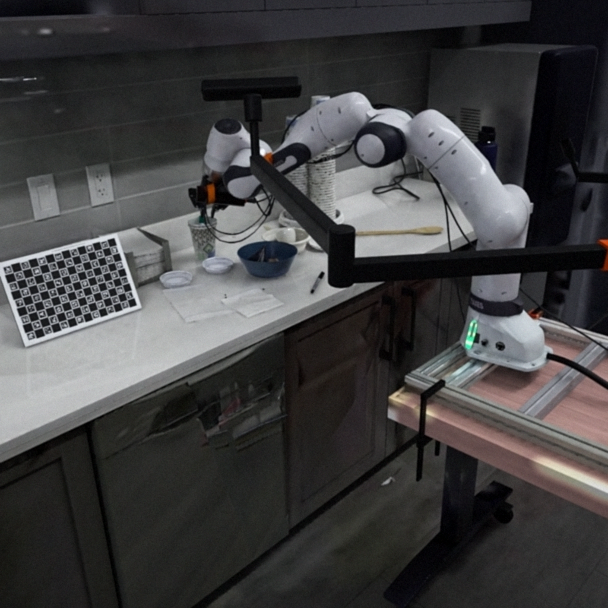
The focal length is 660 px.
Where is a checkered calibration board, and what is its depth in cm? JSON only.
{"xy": [86, 292], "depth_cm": 165.0}
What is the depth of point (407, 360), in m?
2.26
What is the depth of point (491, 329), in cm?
156.5
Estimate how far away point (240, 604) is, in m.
1.91
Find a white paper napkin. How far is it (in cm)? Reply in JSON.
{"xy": [203, 305], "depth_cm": 174.5}
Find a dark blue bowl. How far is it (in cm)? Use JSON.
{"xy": [279, 249], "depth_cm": 199.8}
